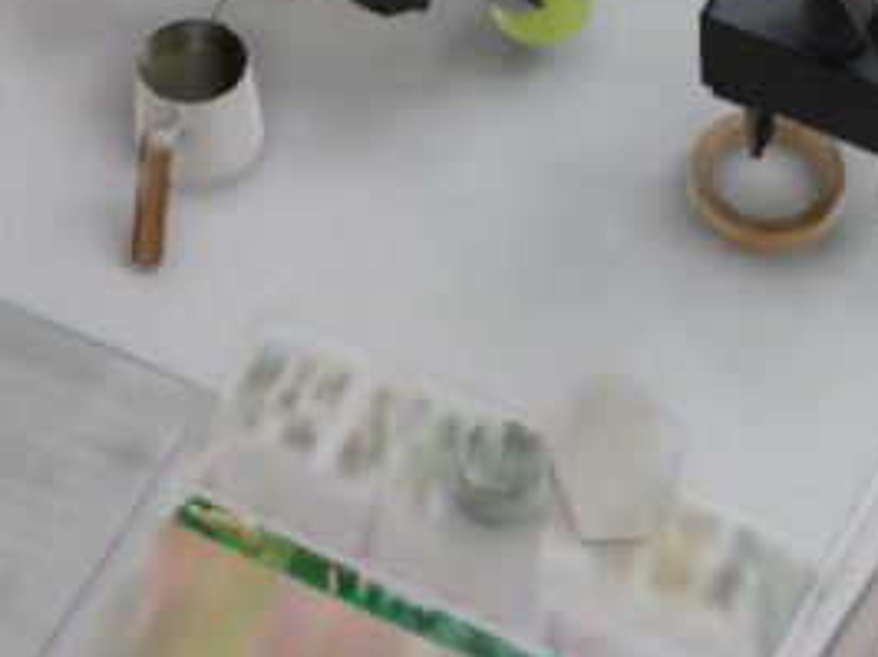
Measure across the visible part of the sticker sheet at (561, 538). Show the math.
Physical span ≈ 36.5 cm
Opposite edges: (228, 383), (781, 641)
Span in pixels = √((781 − 228)² + (641 − 383)²) = 610 px
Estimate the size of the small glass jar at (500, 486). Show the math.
Physical span ≈ 6.2 cm
Opposite edges: (500, 419), (500, 528)
Span in pixels = 528 − 419 = 109 px
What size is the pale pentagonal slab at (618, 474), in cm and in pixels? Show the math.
Physical span ≈ 8.5 cm
Opposite edges: (557, 419), (659, 511)
Span in pixels = √((659 − 557)² + (511 − 419)²) = 137 px
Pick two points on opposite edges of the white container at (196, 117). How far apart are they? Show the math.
Physical span ≈ 7.3 cm
Opposite edges: (135, 96), (256, 98)
Span in pixels = √((256 − 135)² + (98 − 96)²) = 121 px
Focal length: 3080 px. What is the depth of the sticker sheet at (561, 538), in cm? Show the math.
Distance from the camera = focal length × physical span ÷ span in pixels = 3080 × 36.5 ÷ 610 = 184.3 cm
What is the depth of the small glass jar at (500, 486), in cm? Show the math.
Distance from the camera = focal length × physical span ÷ span in pixels = 3080 × 6.2 ÷ 109 = 175.2 cm
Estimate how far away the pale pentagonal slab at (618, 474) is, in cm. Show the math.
Distance from the camera = focal length × physical span ÷ span in pixels = 3080 × 8.5 ÷ 137 = 191.1 cm
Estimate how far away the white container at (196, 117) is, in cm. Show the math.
Distance from the camera = focal length × physical span ÷ span in pixels = 3080 × 7.3 ÷ 121 = 185.8 cm
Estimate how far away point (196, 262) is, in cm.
189.8
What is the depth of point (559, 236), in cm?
193.7
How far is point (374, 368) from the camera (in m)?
1.858
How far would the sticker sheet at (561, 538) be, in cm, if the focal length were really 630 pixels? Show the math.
Distance from the camera = focal length × physical span ÷ span in pixels = 630 × 36.5 ÷ 610 = 37.7 cm
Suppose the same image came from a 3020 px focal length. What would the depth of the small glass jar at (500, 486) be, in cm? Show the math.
Distance from the camera = focal length × physical span ÷ span in pixels = 3020 × 6.2 ÷ 109 = 171.8 cm
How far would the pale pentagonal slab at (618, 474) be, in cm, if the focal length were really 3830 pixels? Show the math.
Distance from the camera = focal length × physical span ÷ span in pixels = 3830 × 8.5 ÷ 137 = 237.6 cm
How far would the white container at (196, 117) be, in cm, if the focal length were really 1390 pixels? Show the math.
Distance from the camera = focal length × physical span ÷ span in pixels = 1390 × 7.3 ÷ 121 = 83.9 cm
